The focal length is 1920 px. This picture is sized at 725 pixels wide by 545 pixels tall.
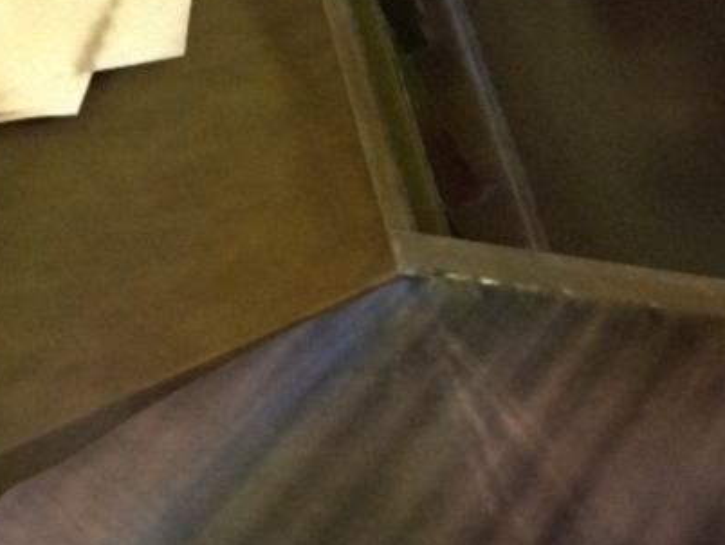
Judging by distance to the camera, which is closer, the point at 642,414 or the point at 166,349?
the point at 166,349

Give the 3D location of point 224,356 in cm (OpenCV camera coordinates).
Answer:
(-4.1, 2.5, 57.1)

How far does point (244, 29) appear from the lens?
2.152 ft

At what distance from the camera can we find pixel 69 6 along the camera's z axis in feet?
2.268

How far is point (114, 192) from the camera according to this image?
24.91 inches

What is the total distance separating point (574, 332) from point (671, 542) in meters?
0.127

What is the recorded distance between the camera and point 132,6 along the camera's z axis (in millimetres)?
682

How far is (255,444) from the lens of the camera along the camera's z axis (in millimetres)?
602

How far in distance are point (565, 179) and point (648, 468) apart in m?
0.278

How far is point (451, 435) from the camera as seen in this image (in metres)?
0.617

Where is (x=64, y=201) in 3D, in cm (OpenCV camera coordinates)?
(-9.8, -2.4, 64.0)

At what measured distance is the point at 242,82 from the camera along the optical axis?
2.099 ft

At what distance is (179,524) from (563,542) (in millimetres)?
138

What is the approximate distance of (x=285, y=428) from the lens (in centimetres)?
59.9

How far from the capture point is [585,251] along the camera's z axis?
34.41 inches

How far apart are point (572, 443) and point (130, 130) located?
180 mm

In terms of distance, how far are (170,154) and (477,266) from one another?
0.390ft

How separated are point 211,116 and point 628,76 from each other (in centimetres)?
34.6

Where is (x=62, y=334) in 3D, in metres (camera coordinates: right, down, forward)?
(-0.093, 0.019, 0.602)
